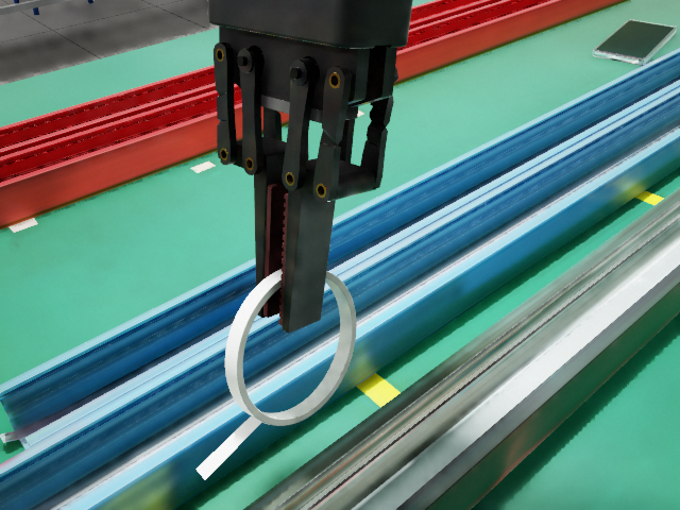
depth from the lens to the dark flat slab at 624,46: 99.6 cm
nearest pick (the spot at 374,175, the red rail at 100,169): the spot at 374,175
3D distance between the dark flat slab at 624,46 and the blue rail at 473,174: 48.4 cm
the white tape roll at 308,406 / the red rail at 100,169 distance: 43.3 cm
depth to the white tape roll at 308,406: 36.3 cm
